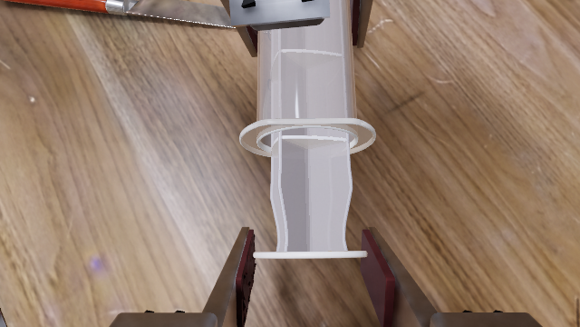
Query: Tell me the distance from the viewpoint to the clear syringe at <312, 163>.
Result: 0.163 meters.
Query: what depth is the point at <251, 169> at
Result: 0.225 meters.
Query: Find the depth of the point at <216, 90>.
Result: 0.239 meters.
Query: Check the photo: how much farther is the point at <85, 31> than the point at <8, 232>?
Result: 0.035 meters.
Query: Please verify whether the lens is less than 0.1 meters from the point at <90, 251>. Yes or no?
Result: No.
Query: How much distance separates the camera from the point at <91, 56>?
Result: 0.245 meters.
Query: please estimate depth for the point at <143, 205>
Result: 0.219 meters.
